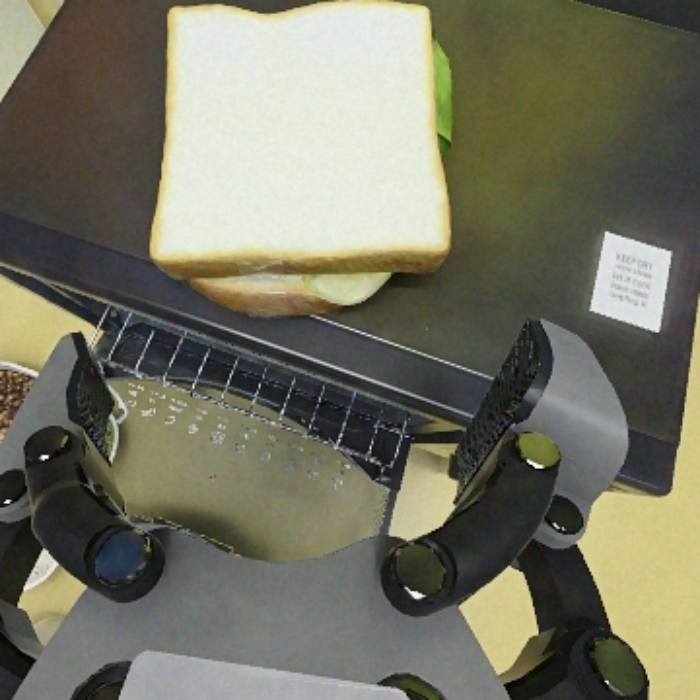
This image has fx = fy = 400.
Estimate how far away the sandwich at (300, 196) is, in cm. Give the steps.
Real span: about 12.6 cm
Opposite edges: (300, 7), (300, 314)
Span in pixels = 314 - 7 = 307 px
Depth = focal length * real span / span in pixels = 400 * 12.6 / 307 = 16.4 cm
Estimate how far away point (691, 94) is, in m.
0.197
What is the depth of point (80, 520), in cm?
6.2
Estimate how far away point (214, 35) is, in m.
0.163
